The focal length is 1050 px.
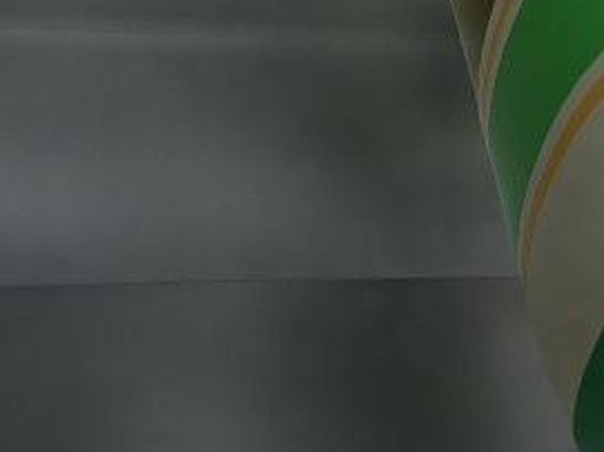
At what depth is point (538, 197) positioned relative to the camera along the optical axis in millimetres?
213

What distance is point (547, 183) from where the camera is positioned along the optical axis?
0.208m

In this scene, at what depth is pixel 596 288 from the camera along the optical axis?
186 millimetres

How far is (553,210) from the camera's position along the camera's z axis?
8.02 inches

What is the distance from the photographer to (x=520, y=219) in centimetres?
22.8

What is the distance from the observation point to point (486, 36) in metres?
0.255

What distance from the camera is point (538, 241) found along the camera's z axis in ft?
0.701

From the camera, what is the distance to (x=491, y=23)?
25.1 cm

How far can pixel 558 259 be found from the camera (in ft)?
0.659

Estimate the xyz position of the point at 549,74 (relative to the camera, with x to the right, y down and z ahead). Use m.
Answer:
(0.051, -0.031, 0.212)

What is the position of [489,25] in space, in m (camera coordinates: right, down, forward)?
(0.046, -0.049, 0.253)

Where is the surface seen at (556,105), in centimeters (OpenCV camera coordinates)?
(5.1, -2.4, 20.7)
